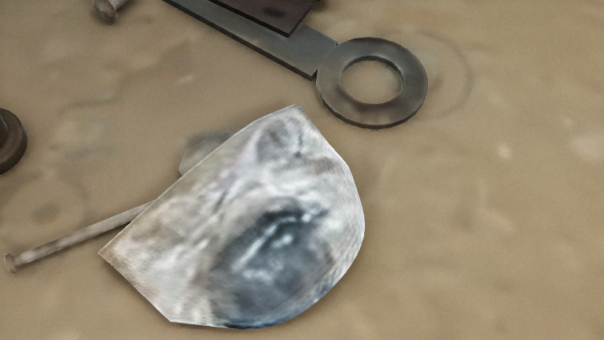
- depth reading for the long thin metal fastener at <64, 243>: 19.7 cm
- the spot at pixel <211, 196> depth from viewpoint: 20.1 cm
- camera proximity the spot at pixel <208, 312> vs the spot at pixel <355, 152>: the spot at pixel <208, 312>
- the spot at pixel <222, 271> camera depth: 18.6 cm
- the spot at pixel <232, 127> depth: 22.5 cm
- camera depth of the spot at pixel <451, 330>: 19.1 cm
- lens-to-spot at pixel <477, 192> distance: 21.5 cm
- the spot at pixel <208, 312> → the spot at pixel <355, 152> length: 7.3 cm
